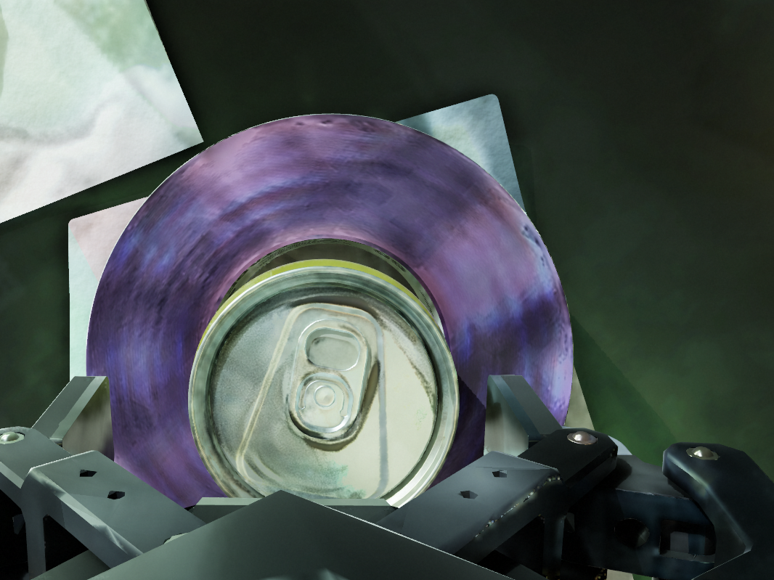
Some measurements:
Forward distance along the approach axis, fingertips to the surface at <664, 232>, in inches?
4.5 in
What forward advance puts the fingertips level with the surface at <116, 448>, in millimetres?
55 mm
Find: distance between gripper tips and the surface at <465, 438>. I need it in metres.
0.082 m
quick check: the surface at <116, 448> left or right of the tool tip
left
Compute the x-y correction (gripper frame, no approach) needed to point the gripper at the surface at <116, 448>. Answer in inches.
left by 2.3 in, down by 1.5 in
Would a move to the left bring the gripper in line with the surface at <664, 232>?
no
